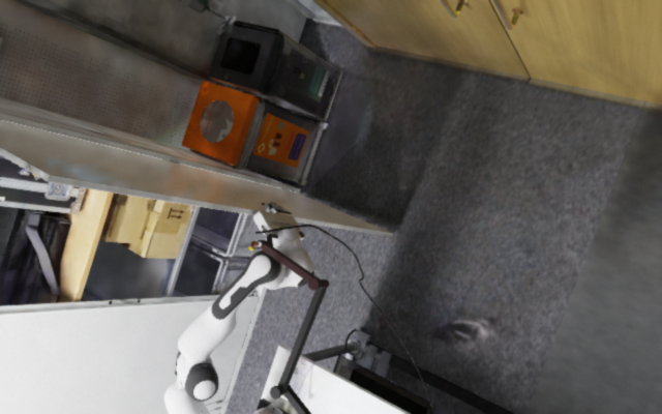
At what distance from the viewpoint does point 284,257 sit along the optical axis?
156.3 centimetres

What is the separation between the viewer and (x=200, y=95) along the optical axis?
270.5 cm

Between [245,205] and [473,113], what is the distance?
4.643 ft

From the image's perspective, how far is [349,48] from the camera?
3.126 metres

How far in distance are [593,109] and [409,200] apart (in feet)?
3.084

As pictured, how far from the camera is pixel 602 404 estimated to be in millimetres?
2362

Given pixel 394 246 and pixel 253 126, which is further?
pixel 394 246

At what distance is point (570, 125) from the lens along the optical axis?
253.6 centimetres

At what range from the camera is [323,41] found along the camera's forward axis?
126.41 inches

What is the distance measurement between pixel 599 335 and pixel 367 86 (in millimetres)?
1661

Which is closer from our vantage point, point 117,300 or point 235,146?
point 117,300

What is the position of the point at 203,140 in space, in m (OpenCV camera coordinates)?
(-0.605, -0.316, 2.663)

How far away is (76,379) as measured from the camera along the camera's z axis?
2244 mm

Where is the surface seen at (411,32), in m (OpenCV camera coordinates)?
(0.367, -0.798, 2.573)

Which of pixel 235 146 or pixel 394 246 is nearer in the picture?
pixel 235 146

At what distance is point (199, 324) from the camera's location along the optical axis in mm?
1722

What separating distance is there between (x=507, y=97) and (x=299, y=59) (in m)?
1.022
